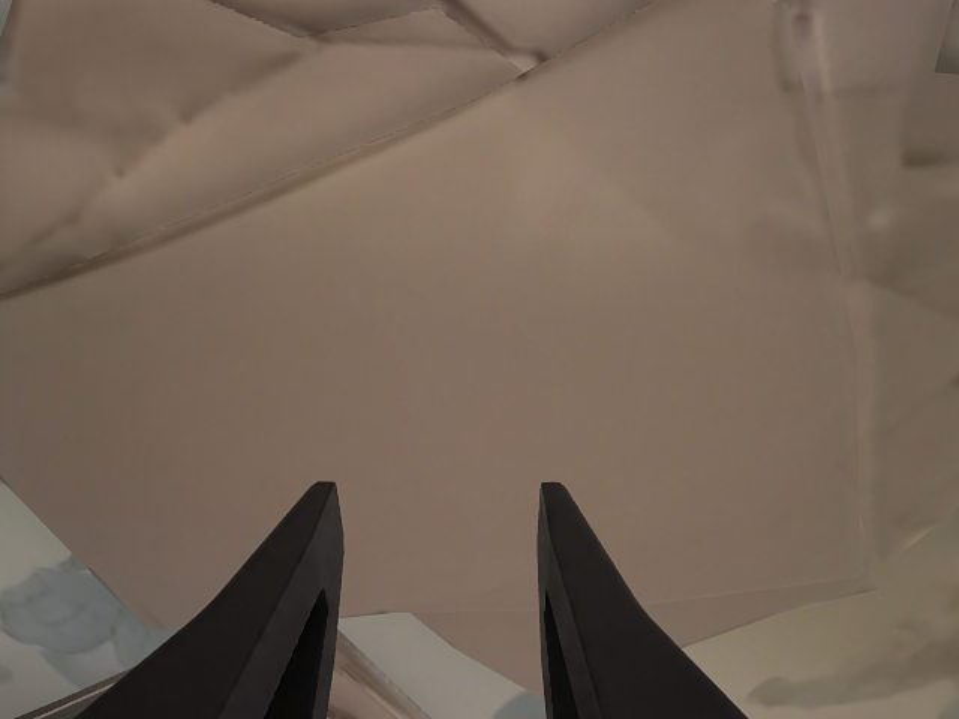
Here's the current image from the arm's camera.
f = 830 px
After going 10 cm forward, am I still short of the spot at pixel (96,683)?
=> No
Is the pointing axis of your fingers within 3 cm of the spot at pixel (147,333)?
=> No
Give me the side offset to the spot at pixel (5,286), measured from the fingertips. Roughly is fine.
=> 9 cm to the left
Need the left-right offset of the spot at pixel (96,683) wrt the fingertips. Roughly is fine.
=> 12 cm to the left
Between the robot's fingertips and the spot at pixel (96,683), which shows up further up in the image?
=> The robot's fingertips
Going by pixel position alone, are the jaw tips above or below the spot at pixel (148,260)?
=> Below
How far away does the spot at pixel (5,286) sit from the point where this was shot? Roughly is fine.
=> 17 cm
